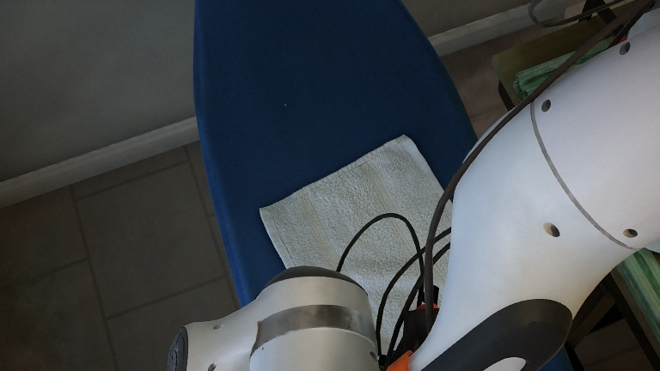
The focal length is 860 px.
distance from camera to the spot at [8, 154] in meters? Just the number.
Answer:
1.94
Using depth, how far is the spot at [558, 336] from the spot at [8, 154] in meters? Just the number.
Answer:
1.69
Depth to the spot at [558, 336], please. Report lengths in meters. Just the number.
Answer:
0.50
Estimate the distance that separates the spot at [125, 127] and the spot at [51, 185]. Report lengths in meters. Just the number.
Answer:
0.26
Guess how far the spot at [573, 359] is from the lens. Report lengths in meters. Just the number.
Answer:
1.72
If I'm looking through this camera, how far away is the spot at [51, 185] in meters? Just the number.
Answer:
2.10
